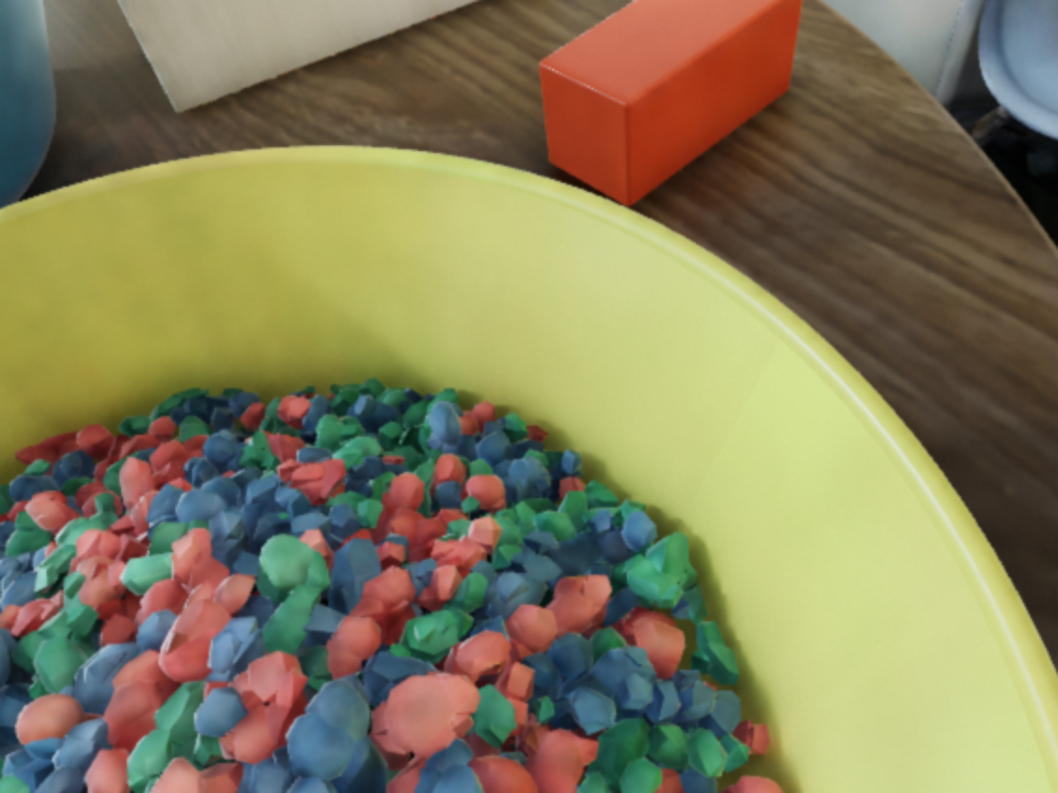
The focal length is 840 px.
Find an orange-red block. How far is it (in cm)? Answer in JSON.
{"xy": [696, 23], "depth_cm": 19.4}
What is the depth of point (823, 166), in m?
0.202
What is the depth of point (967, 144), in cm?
19.8
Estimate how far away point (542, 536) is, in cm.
10.9
